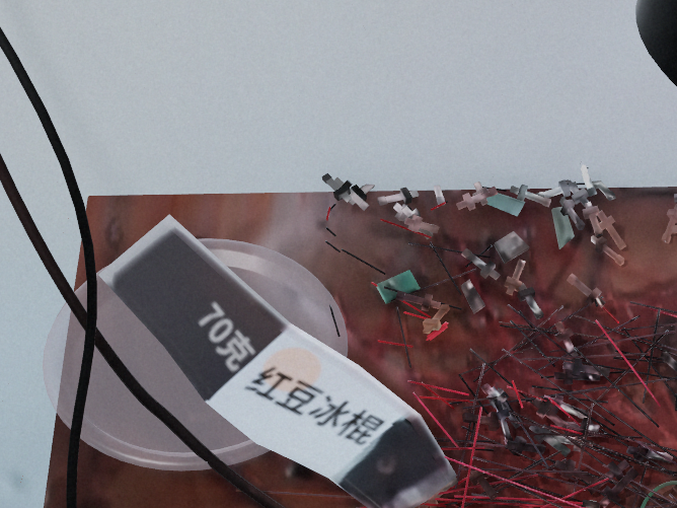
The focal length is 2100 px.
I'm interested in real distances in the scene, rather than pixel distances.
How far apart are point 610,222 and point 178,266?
0.651 feet

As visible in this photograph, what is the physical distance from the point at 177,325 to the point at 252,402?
0.053m

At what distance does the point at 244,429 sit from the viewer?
34.60 inches

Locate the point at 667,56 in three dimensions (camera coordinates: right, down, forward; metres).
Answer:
(0.062, -0.037, 0.393)

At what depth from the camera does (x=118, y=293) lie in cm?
92.8

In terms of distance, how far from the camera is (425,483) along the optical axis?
2.830 ft

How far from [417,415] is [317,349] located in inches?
2.12

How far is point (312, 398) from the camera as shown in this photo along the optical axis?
88.8cm

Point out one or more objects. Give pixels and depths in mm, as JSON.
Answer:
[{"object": "label packet", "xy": [322, 418], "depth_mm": 882}]

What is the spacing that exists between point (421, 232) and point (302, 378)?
0.119 m

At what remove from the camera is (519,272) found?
0.954 meters

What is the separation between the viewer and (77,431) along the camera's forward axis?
79.1cm

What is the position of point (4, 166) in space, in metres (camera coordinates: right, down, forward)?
(-0.143, -0.037, 0.901)

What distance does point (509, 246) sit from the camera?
3.142 ft

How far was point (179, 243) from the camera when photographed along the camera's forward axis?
0.947 meters
